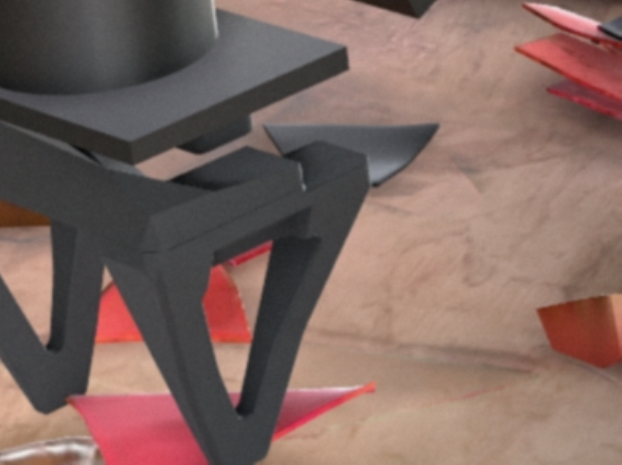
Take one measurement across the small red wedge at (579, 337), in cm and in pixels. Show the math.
Physical span ≈ 1.7 cm
Edge pixels: (579, 299), (579, 359)
Apparent span = 359 - 299 = 60 px
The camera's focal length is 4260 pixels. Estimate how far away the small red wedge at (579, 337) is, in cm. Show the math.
Depth = focal length × physical span / apparent span = 4260 × 1.7 / 60 = 120.7 cm
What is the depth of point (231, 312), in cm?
124.2
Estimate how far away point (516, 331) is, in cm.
122.7
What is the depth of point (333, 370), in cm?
120.7
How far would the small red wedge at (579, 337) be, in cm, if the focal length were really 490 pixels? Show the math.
Depth = focal length × physical span / apparent span = 490 × 1.7 / 60 = 13.9 cm
